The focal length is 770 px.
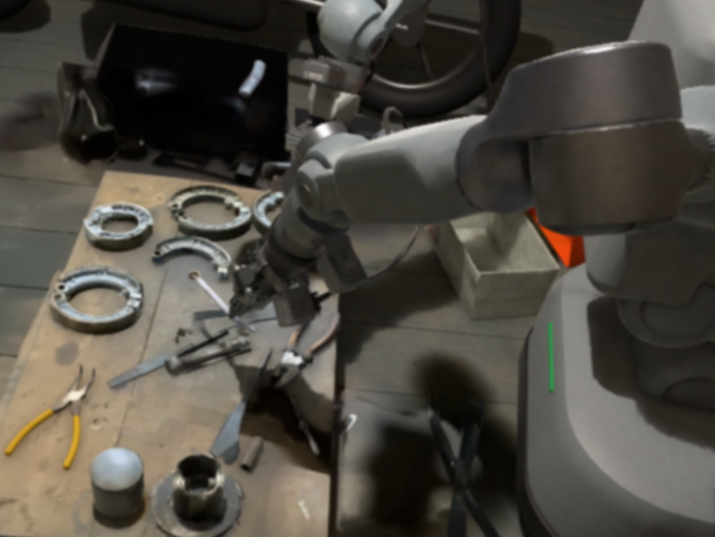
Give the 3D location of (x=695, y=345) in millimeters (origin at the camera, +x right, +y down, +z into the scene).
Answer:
(477, 109, 1097)

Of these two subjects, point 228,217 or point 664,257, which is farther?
point 228,217

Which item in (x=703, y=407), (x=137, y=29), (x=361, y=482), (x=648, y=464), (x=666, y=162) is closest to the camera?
(x=666, y=162)

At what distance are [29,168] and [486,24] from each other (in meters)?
1.199

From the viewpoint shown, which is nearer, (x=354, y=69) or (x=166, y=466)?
(x=166, y=466)

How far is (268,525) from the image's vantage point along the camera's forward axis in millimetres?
888

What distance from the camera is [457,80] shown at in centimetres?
213.5

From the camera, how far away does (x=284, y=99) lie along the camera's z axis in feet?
6.046

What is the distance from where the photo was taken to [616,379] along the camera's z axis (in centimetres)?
114.1

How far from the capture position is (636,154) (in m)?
0.452

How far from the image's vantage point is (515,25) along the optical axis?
2019mm

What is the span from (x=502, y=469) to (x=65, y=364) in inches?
29.24

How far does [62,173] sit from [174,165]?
0.259 metres

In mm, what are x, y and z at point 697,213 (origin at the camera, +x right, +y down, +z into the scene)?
(381, -61, 880)

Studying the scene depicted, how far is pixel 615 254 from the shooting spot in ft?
3.233

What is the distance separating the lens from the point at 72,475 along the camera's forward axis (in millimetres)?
895

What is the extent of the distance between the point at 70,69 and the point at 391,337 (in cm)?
98.7
